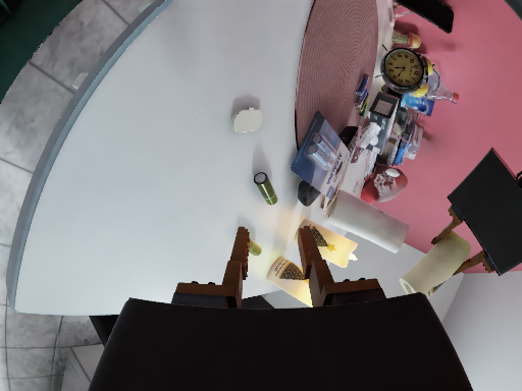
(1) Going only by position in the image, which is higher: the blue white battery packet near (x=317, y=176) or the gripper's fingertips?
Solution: the blue white battery packet near (x=317, y=176)
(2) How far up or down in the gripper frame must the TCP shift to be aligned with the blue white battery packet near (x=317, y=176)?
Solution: down 3.4 cm
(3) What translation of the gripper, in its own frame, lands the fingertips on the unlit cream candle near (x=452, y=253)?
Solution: right 25.3 cm / down 8.8 cm / forward 5.0 cm
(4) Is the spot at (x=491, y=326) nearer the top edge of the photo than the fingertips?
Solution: no
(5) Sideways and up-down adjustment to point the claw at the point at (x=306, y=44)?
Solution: right 3.6 cm / up 13.3 cm
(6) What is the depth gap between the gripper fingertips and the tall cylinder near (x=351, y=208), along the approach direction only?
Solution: 31.9 cm
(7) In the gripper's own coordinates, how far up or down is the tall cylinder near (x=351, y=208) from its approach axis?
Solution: down 18.5 cm
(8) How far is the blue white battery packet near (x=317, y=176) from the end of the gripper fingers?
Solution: 18.4 cm
